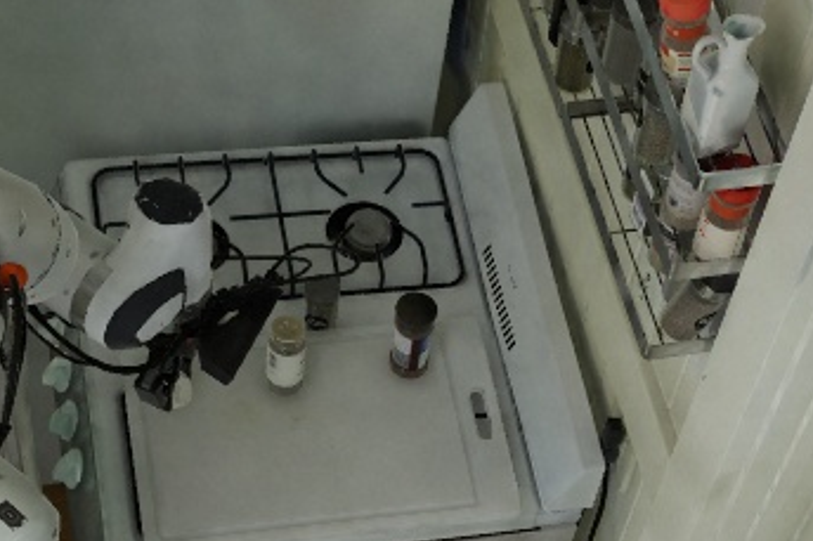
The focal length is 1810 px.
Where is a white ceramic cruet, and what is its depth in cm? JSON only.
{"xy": [729, 69], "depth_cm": 148.1}
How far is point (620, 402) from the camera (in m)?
2.094
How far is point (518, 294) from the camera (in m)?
2.285
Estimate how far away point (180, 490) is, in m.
2.103
